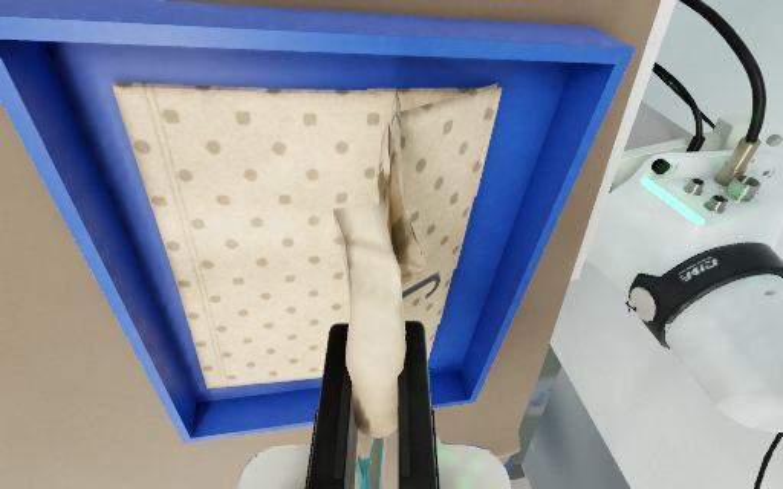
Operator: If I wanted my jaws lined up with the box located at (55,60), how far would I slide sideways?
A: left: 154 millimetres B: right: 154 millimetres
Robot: A
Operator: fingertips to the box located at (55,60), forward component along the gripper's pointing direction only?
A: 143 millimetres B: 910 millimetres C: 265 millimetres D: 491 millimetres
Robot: A
